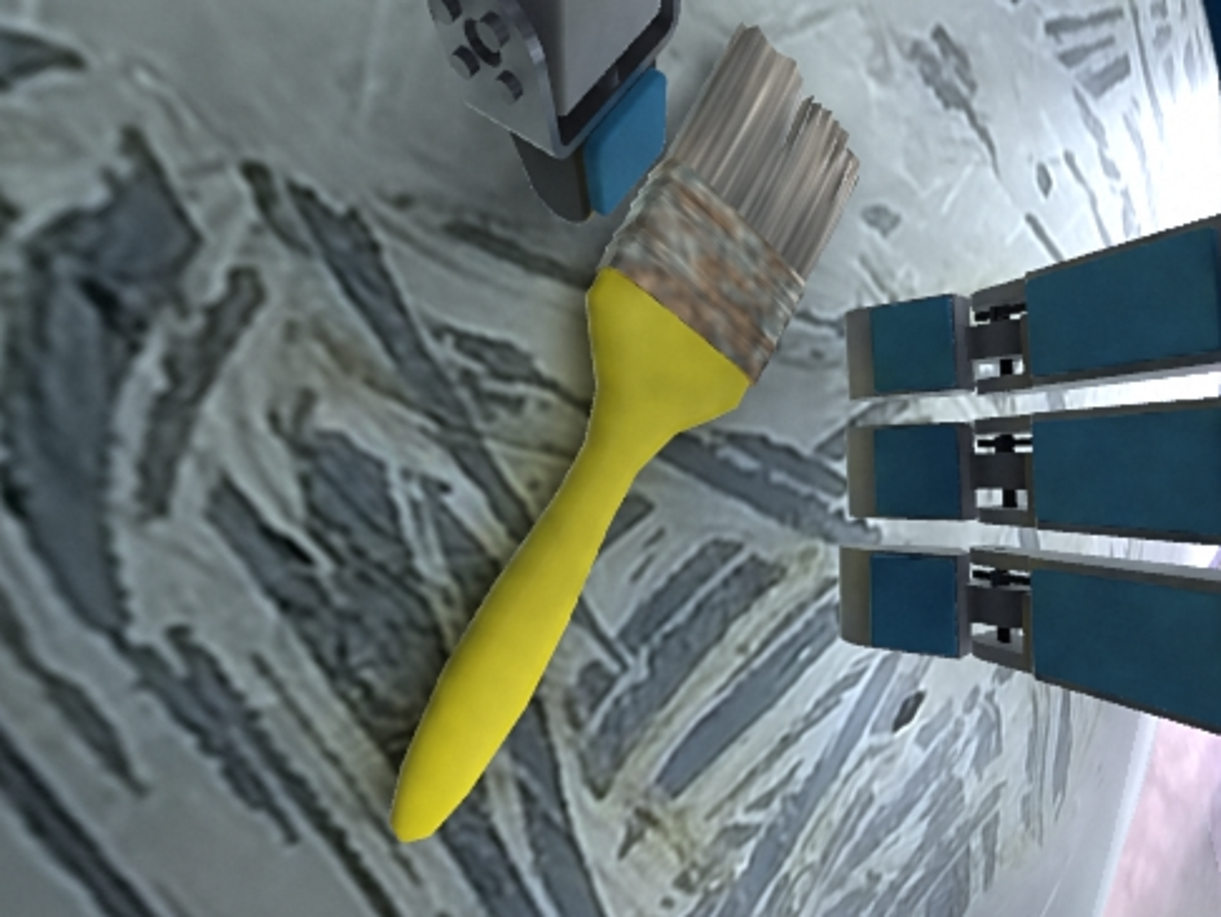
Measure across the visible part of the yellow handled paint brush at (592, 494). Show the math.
Physical size ≈ 20.3 cm
Edge pixels: (421, 838), (801, 77)
Apparent size = √((801 - 421)² + (838 - 77)²) = 851 px
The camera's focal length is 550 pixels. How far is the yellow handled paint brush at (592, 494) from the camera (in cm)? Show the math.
Depth = focal length · physical size / apparent size = 550 · 20.3 / 851 = 13.1 cm
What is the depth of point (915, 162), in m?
0.187
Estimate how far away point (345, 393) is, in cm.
11.3
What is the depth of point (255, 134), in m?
0.103
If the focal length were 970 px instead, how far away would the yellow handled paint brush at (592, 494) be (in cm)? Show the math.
Depth = focal length · physical size / apparent size = 970 · 20.3 / 851 = 23.1 cm
